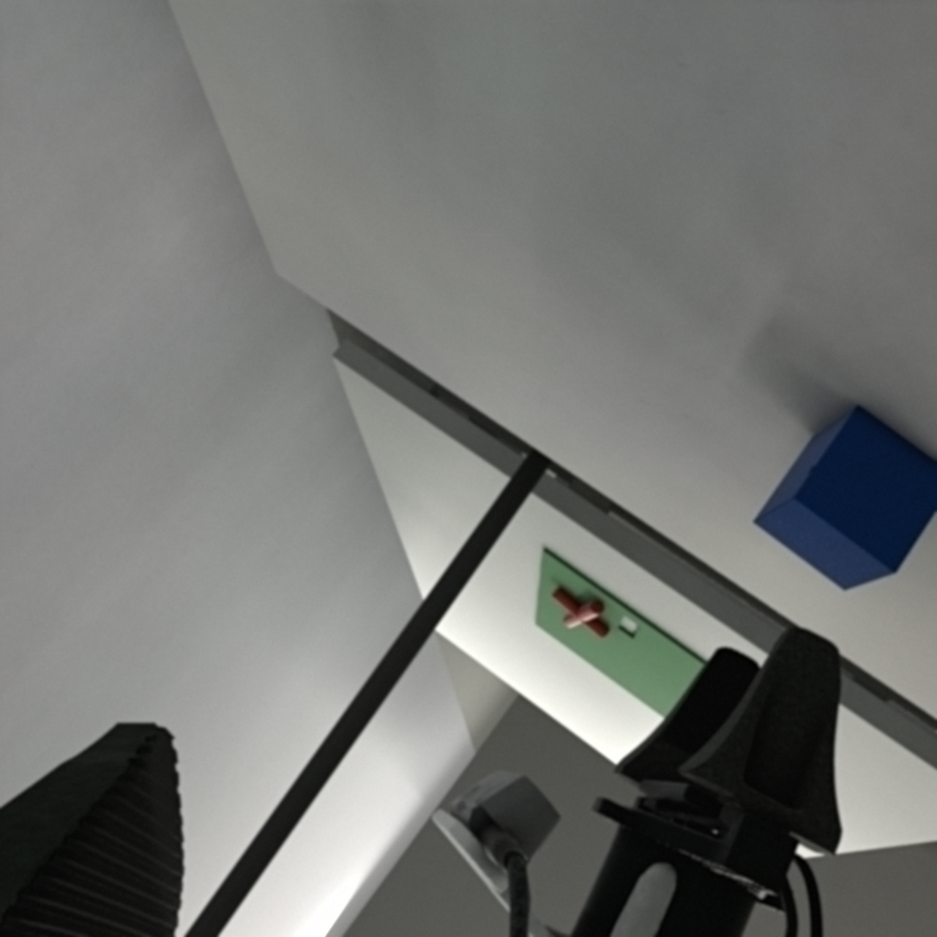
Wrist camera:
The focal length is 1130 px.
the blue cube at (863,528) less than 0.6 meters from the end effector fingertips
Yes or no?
Yes

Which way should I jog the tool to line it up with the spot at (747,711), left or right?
Right

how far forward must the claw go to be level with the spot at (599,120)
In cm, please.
33.5 centimeters

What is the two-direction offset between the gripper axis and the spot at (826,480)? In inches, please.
Right by 5.1 inches; down by 2.9 inches

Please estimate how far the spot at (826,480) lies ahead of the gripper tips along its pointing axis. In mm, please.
326 millimeters

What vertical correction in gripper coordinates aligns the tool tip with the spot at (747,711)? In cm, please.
Down by 13.4 centimeters

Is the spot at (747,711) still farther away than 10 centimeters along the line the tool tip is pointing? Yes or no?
Yes

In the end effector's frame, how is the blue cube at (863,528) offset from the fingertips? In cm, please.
Right by 14.3 centimeters; down by 9.1 centimeters; forward by 31.7 centimeters

